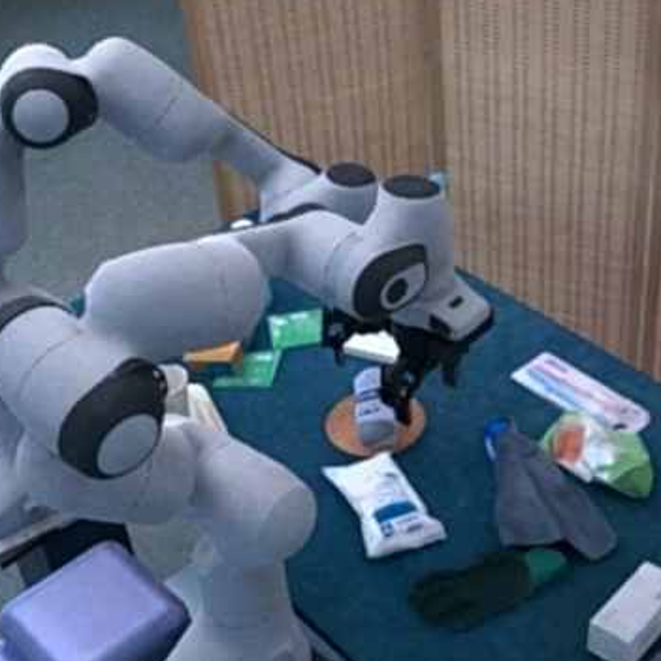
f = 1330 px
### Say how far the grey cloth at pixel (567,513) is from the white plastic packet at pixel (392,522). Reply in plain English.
Around 0.25 m.

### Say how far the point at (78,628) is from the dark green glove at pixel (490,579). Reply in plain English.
Around 0.56 m.

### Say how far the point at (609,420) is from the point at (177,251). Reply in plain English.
Around 0.98 m.

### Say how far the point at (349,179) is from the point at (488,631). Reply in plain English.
Around 0.64 m.

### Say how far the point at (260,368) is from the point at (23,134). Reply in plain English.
Around 0.71 m.

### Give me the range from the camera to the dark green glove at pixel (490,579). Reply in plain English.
Approximately 1.81 m.

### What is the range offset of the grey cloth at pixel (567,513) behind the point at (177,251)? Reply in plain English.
Estimated 0.57 m.

